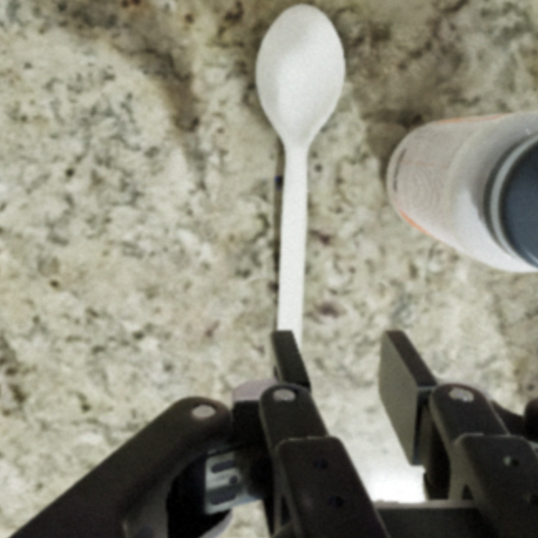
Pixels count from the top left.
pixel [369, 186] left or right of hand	Right.
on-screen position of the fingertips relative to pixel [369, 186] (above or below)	Below.
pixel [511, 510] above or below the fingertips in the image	Below.
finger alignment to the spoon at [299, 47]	3 mm to the left and 100 mm up.
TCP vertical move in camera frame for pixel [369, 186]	Up.
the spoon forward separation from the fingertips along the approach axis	93 mm.
